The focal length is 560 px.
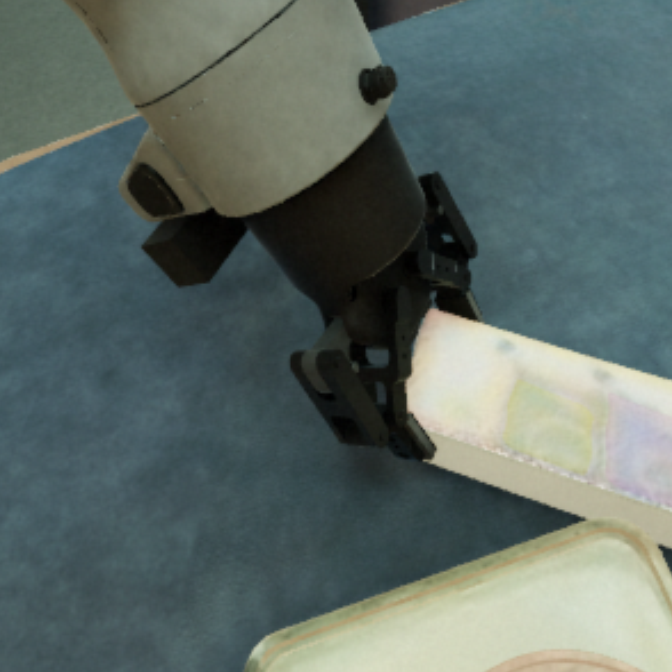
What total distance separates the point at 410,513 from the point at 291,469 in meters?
0.080

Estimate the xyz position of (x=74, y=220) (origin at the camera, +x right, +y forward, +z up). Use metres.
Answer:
(-0.219, 0.531, 0.085)

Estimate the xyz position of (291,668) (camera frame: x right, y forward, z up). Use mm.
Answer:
(-19, 222, -146)

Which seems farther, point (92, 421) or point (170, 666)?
point (92, 421)

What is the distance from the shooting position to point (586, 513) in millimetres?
290

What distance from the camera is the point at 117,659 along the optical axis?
28.4 cm

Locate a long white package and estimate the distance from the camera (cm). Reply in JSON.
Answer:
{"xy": [654, 467], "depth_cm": 27.1}

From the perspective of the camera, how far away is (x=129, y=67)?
212 millimetres

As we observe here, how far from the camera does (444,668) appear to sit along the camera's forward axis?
0.212 metres

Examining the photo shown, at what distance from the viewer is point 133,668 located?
0.279 metres

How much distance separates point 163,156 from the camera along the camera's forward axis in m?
0.239

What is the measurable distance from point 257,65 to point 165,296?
0.284 metres

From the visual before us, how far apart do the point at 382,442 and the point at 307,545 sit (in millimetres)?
90

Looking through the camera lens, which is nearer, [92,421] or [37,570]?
[37,570]

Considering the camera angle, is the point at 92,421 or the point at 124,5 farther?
the point at 92,421

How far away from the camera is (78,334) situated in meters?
0.443

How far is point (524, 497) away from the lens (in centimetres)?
31.1

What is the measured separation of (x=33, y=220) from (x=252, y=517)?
13.99 inches
